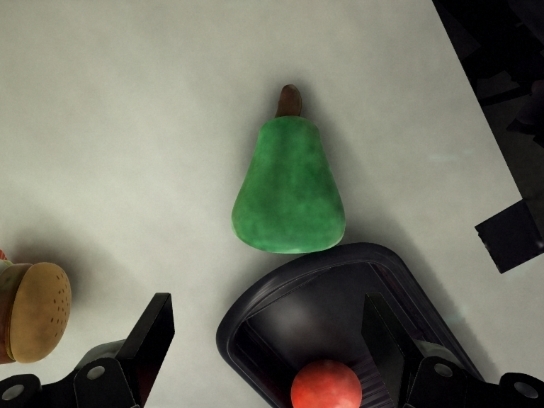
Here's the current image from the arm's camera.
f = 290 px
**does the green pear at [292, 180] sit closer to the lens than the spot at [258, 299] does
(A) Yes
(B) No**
A

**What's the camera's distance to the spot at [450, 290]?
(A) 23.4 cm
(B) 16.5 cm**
A

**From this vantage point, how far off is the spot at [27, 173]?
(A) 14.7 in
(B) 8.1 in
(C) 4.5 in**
B

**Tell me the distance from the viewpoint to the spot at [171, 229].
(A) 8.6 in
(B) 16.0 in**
A

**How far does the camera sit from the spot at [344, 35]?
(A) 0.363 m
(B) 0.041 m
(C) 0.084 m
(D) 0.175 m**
D

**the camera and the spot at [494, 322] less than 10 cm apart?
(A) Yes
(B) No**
B

